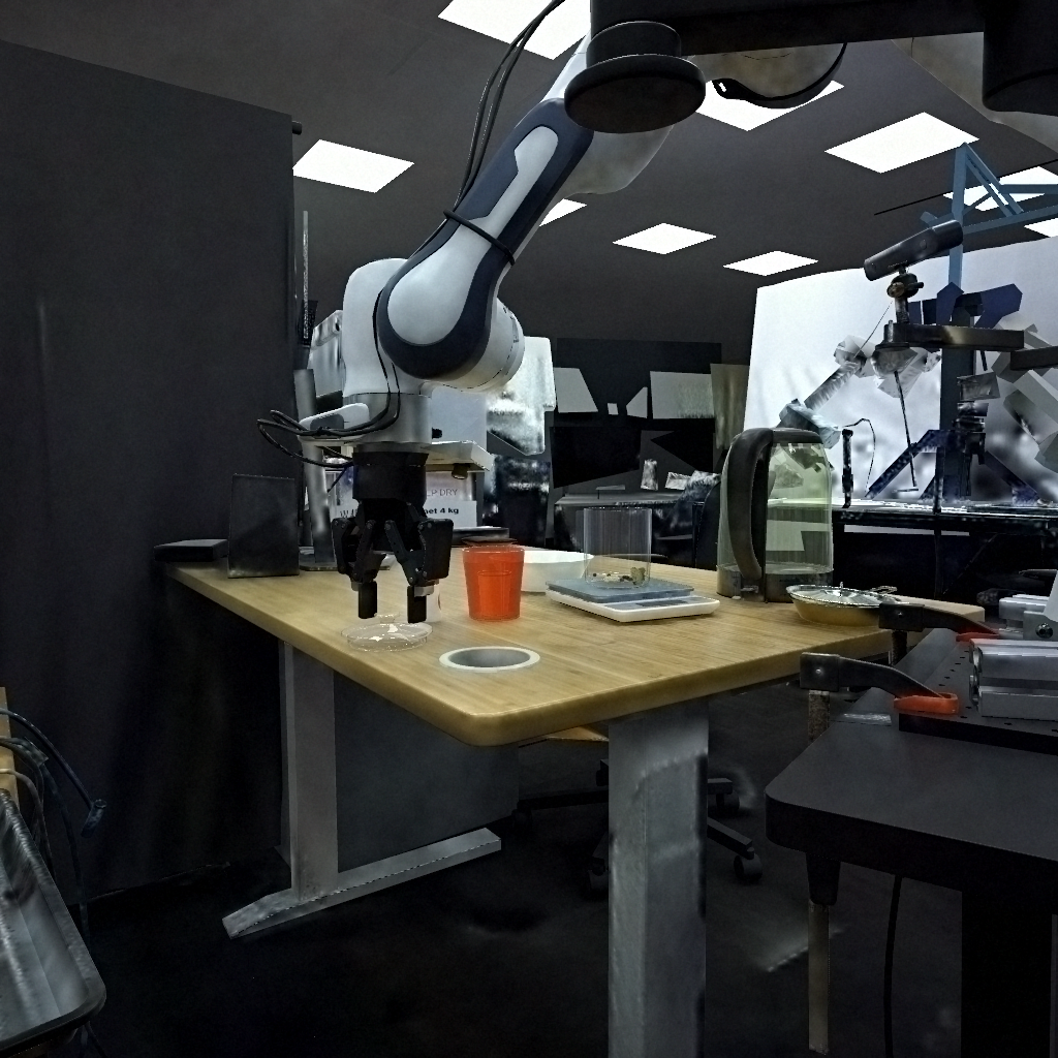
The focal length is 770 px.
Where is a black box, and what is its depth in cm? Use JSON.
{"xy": [256, 533], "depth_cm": 129.8}
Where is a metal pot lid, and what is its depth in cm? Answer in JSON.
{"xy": [811, 591], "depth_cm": 91.4}
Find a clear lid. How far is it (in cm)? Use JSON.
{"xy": [402, 632], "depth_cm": 76.9}
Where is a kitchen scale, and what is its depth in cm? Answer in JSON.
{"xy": [682, 602], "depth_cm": 92.2}
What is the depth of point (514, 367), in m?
0.753
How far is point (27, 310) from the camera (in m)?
1.479
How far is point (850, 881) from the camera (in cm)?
172.6
